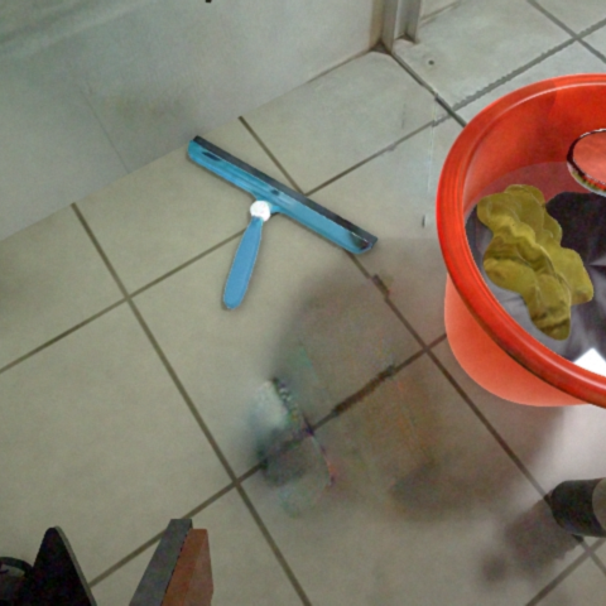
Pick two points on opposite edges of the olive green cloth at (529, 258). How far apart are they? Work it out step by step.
Real size: about 16.0 cm
Opposite edges: (491, 194), (570, 327)
Size in the image = sqrt((570 - 491)^2 + (327 - 194)^2) = 155 px
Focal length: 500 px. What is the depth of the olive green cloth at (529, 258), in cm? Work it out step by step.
Distance = focal length * real size / size in the image = 500 * 16.0 / 155 = 51.6 cm
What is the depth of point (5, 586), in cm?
46.6
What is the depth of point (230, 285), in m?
0.699
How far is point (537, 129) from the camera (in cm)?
52.2
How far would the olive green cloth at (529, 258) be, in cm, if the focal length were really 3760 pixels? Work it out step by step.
Distance = focal length * real size / size in the image = 3760 * 16.0 / 155 = 388.1 cm
